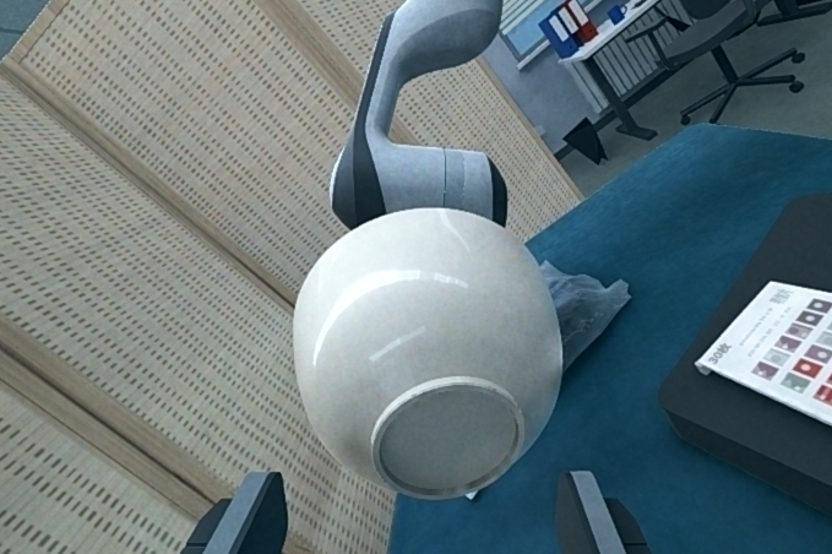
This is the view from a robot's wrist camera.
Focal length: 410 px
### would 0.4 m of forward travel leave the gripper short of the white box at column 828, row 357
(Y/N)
N

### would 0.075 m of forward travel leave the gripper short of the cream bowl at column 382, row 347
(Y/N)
N

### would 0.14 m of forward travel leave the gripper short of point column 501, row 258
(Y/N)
N

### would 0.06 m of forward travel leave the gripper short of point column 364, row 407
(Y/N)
N

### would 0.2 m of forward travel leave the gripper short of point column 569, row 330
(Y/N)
Y

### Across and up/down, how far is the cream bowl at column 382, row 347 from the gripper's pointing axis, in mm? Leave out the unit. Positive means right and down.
-13, -24

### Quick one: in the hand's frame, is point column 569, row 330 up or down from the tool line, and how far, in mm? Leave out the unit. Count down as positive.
167

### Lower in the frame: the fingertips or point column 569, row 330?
the fingertips

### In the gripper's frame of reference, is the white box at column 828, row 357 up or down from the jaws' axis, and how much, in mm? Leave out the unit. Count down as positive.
64

